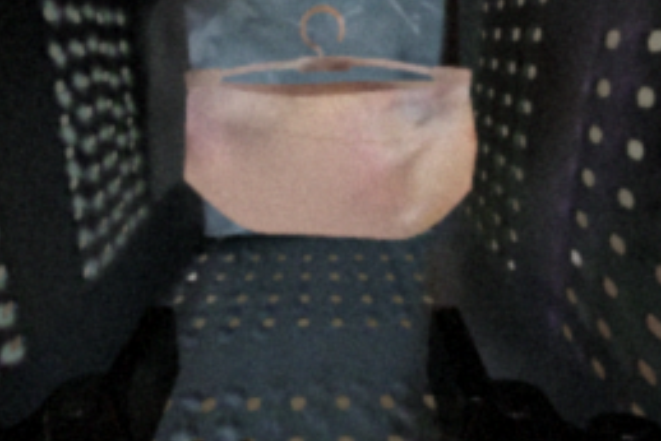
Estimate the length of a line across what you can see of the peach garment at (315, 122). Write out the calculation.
Physical span ≈ 29.3 cm
Endpoints: (186, 122), (474, 122)
Span in the image = 474 - 186 = 288 px
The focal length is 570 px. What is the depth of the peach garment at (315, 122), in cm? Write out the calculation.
Distance = focal length × physical span / span in the image = 570 × 29.3 / 288 = 58.0 cm
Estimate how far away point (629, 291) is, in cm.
33.4
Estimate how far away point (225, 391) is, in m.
0.430
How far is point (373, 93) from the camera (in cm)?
54.6
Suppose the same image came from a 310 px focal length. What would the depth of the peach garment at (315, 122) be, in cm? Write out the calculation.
Distance = focal length × physical span / span in the image = 310 × 29.3 / 288 = 31.5 cm
